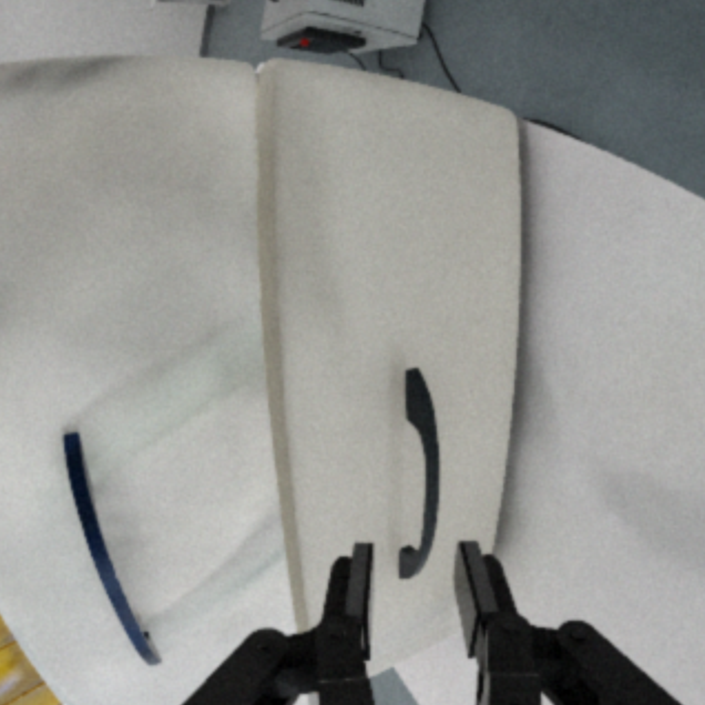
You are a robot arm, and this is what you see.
Now find how far the surface at (302, 187) is from the surface at (577, 444). Give it in centimetres. Say it as you would aloud.
twenty centimetres
How much farther into the scene does the surface at (535, 76) lie than the surface at (615, 249) in centimetres? Say it as you would aloud.
seventy-seven centimetres
camera to the surface at (386, 14) longer than camera to the surface at (302, 187)? True or false?
true
